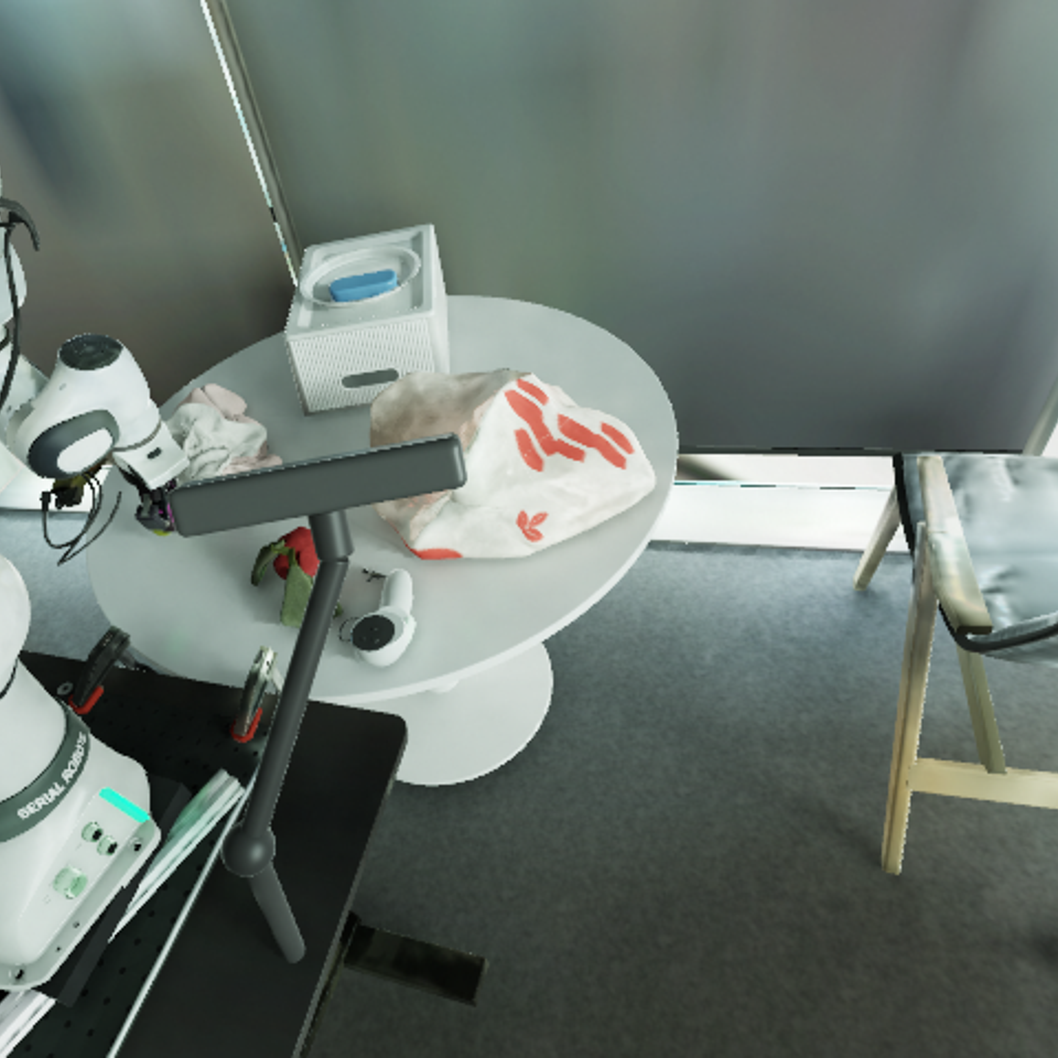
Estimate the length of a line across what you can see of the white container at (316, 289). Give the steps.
True size ≈ 22.5 cm
Edge pixels: (304, 295), (418, 257)
Size in the image = √((418 − 304)² + (295 − 257)²) = 120 px
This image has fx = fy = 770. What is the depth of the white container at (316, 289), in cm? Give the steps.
Distance from the camera = focal length × true size ÷ size in the image = 770 × 22.5 ÷ 120 = 144.4 cm
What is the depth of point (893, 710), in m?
1.585
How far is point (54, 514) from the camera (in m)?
2.638
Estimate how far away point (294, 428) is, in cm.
140.9
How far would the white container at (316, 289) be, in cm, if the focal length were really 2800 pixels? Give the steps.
Distance from the camera = focal length × true size ÷ size in the image = 2800 × 22.5 ÷ 120 = 525.0 cm
